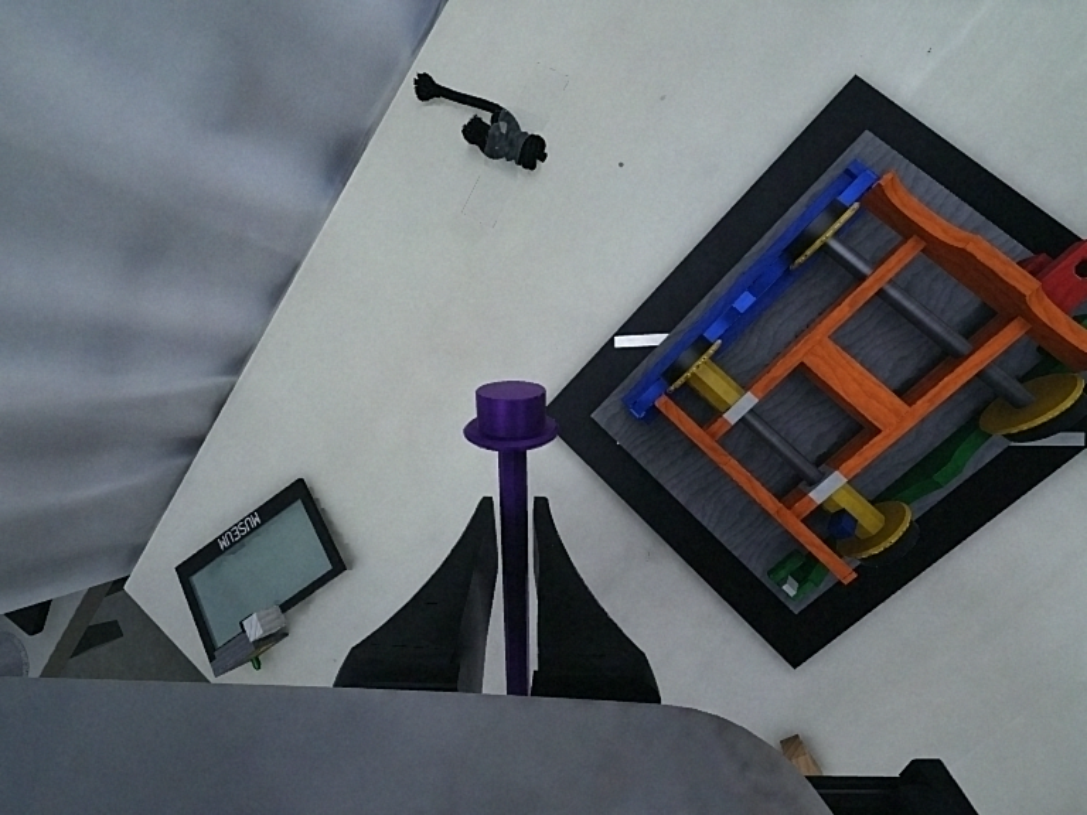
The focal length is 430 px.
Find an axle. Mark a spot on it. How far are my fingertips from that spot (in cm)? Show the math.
Where the fingertips would meet: at (516, 521), depth ≈ 14.5 cm
Axle: at (692, 362), depth ≈ 24.8 cm
Forward = object depth − fingertip depth = 24.8 − 14.5 = 10.3 cm
Right of the fingertips ≈ 9.5 cm
Down from the fingertips ≈ -6.4 cm
Total distance = √(forward² + right² + down²) = √(10.3² + 9.5² + (-6.4)²) = 15.4 cm
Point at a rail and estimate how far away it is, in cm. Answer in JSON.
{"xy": [756, 287], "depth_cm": 26.5}
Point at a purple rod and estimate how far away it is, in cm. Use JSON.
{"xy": [511, 430], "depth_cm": 11.5}
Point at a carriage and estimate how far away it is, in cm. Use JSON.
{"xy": [1056, 411], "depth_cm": 20.7}
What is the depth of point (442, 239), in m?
0.349
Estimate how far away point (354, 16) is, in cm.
29.8
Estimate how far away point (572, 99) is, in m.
0.319
